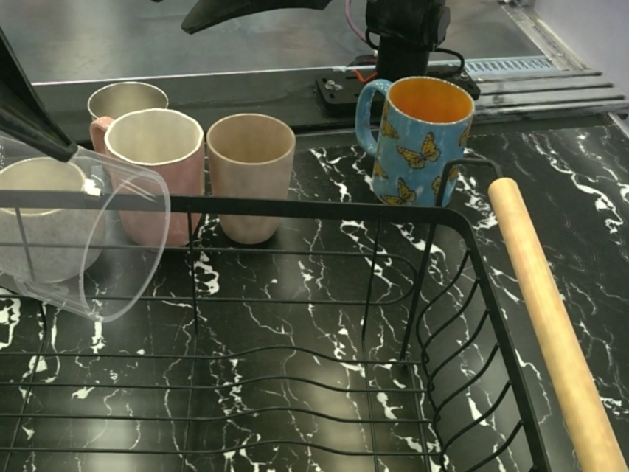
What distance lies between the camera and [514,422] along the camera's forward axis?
0.558 meters

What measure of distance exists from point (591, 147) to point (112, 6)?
2.230 ft

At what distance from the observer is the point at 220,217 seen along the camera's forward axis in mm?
664

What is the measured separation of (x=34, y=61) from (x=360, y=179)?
17.69 inches

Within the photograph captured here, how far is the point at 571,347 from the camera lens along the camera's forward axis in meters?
0.351

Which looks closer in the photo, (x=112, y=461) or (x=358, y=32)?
(x=112, y=461)

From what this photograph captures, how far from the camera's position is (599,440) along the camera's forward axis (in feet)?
1.032

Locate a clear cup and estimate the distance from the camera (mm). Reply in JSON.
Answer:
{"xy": [4, 209], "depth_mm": 298}

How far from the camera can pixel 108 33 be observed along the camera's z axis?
959 millimetres

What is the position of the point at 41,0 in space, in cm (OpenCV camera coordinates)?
(-39.0, -33.7, 101.2)

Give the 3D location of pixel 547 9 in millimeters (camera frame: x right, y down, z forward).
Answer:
(364, -353, 1112)

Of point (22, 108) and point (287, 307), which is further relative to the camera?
point (287, 307)

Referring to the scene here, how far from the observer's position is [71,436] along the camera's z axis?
0.518 meters

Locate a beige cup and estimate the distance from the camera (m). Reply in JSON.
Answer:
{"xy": [240, 144], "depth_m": 0.673}

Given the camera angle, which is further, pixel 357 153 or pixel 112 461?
pixel 357 153

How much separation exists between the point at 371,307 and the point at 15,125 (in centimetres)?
39.4

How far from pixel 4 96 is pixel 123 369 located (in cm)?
30.0

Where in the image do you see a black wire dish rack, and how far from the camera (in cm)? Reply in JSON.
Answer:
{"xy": [538, 278], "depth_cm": 38.5}

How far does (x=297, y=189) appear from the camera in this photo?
75.1 cm

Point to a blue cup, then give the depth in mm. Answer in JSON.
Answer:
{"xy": [423, 132], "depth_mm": 658}

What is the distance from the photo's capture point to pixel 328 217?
0.496 m
